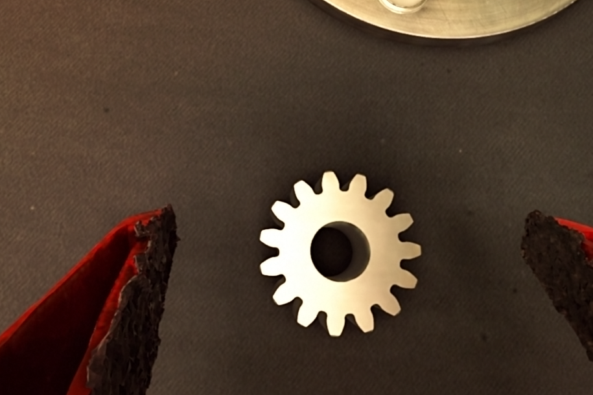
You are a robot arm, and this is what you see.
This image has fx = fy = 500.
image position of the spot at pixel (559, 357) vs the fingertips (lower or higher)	Lower.
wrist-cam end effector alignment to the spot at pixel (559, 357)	70 millimeters to the right; 53 millimeters down.
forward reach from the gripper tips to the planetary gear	26 millimeters.
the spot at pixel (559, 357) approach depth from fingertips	28 millimeters.
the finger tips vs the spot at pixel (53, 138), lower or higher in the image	Lower.
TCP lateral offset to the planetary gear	8 millimeters to the right.
